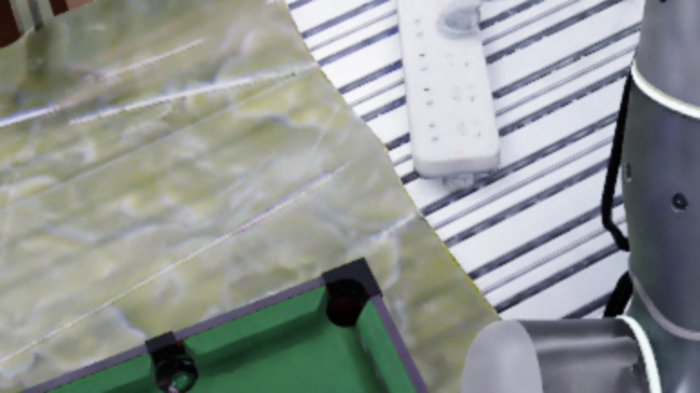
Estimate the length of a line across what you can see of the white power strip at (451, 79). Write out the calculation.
Real span ≈ 7.7 cm
Edge pixels: (404, 85), (487, 76)
Span in the image = √((487 - 404)² + (85 - 76)²) = 83 px
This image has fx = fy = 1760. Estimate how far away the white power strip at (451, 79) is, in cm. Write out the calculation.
Distance from the camera = focal length × real span / span in the image = 1760 × 7.7 / 83 = 163.3 cm
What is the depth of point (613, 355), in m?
0.896
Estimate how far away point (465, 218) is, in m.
1.559
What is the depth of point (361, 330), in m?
1.407
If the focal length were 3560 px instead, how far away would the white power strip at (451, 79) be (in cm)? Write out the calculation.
Distance from the camera = focal length × real span / span in the image = 3560 × 7.7 / 83 = 330.3 cm
